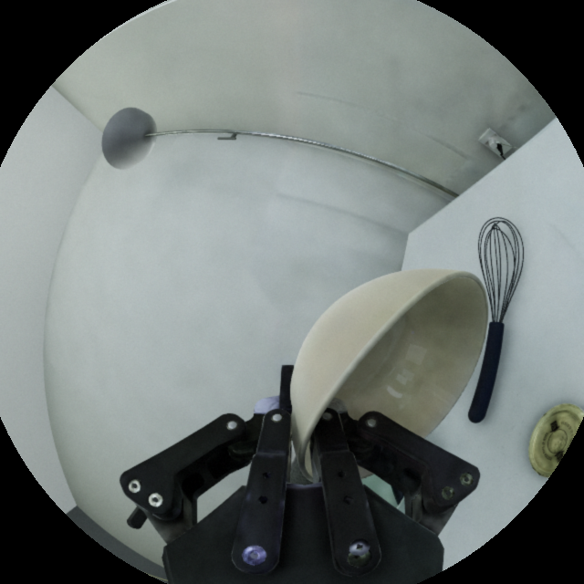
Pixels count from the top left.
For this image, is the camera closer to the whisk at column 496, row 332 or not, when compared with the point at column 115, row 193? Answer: yes
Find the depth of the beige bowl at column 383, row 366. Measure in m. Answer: around 0.17 m
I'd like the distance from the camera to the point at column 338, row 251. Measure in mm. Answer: around 832 mm
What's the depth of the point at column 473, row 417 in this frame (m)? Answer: around 0.16 m
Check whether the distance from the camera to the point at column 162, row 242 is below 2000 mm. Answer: yes
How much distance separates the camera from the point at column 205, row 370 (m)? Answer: around 0.82 m
